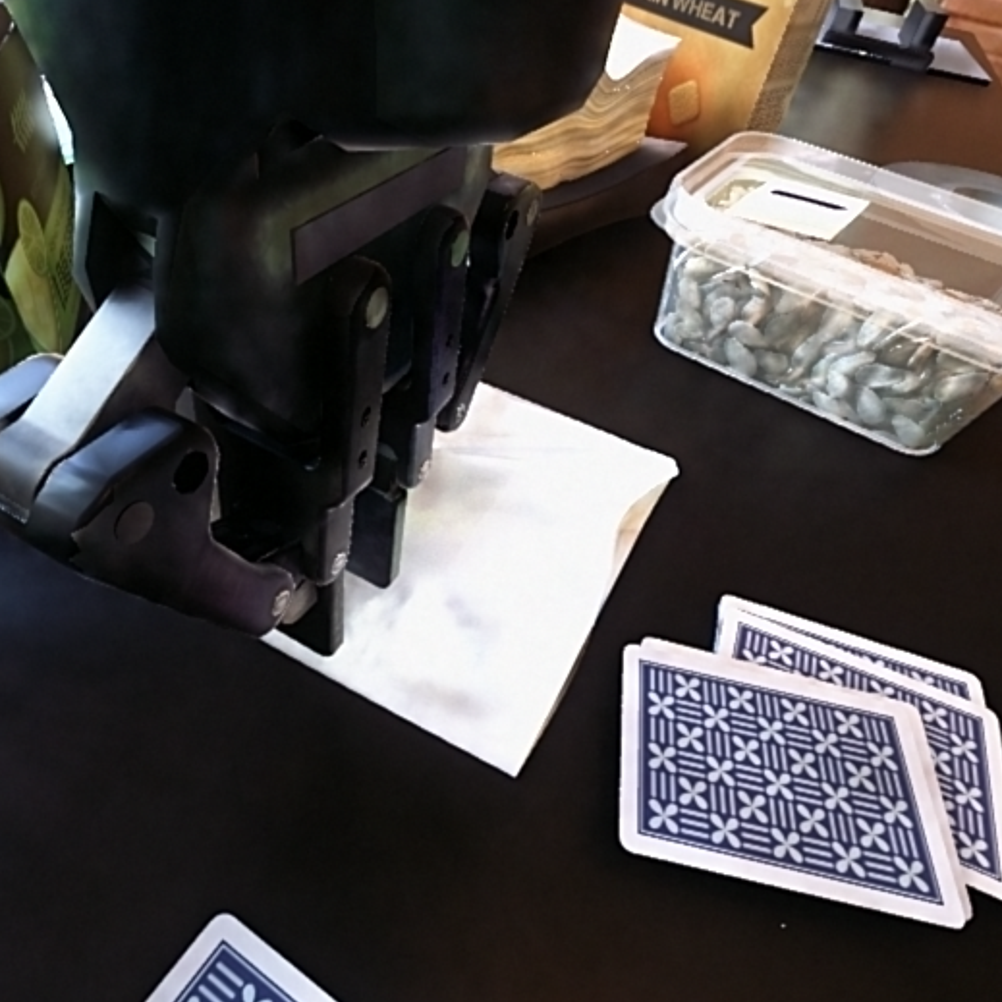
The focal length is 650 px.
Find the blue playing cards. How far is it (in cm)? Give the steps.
Pixel: (688, 761)
Edge pixels: (621, 744), (936, 818)
Span in the image = √((936 - 621)² + (818 - 744)²) = 324 px
True span ≈ 8.8 cm
Depth = focal length × true span / span in the image = 650 × 8.8 / 324 = 17.7 cm
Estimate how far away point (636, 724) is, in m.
0.186
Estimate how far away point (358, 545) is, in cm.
18.3
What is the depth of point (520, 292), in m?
0.356
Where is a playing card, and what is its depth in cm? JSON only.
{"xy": [960, 773], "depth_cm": 19.4}
